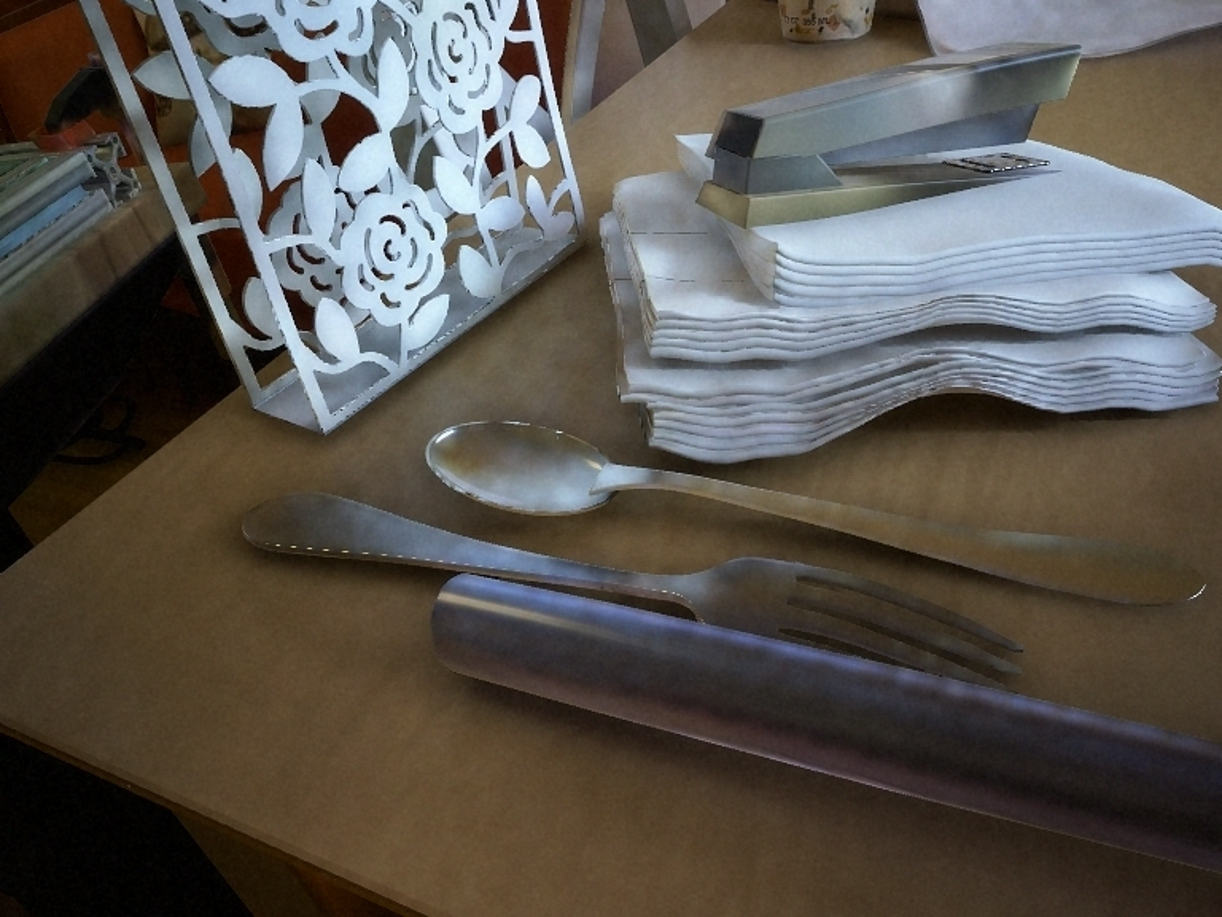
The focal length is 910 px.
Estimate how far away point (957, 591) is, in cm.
21.6
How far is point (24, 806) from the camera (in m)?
0.48
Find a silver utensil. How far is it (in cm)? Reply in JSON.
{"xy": [734, 586], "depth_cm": 20.9}
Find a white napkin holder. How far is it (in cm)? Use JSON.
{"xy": [441, 314], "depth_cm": 33.4}
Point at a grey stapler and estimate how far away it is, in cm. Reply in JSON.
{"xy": [883, 112], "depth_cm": 29.4}
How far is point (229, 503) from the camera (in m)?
0.28
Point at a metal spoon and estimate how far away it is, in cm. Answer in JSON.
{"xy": [487, 464], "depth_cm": 27.3}
